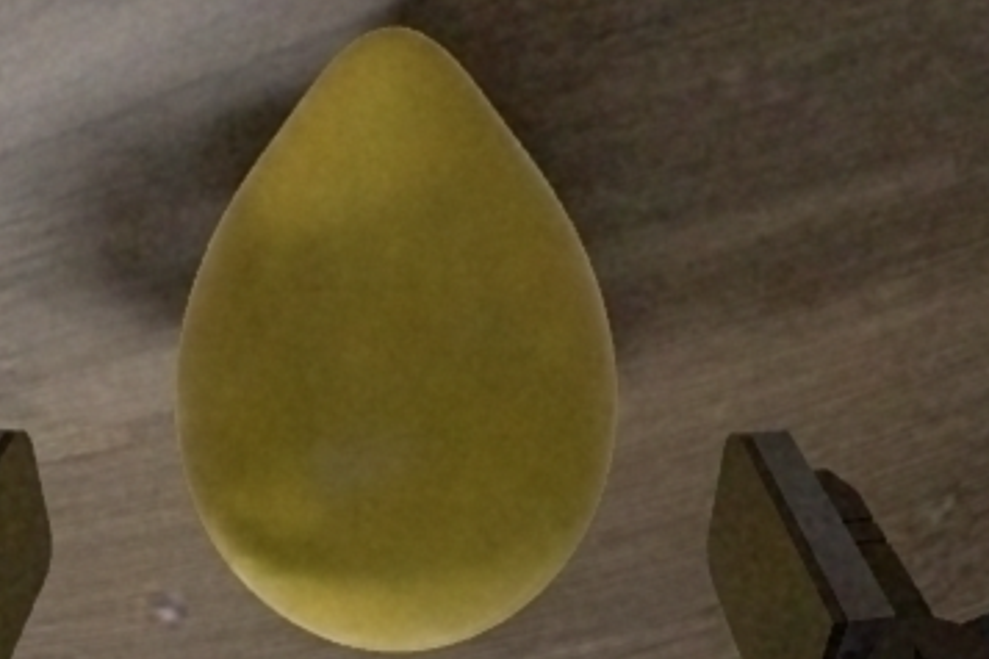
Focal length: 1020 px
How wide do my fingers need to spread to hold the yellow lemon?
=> approx. 0.057 m
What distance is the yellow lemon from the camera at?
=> approx. 0.107 m
